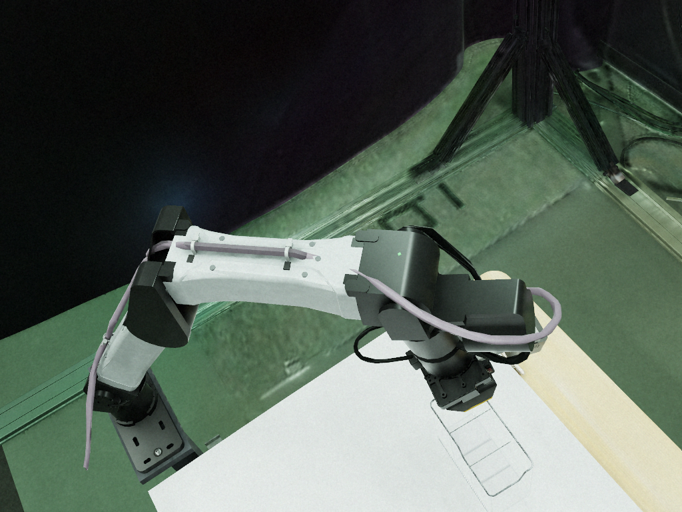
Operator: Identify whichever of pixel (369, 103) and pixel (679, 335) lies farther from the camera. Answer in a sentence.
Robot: Of pixel (369, 103) and pixel (679, 335), the camera is farther from pixel (369, 103).
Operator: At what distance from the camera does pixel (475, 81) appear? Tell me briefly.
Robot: The scene depth at pixel (475, 81) is 2.29 meters.
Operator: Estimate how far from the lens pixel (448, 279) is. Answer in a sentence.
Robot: The estimated depth of pixel (448, 279) from the camera is 0.69 meters.
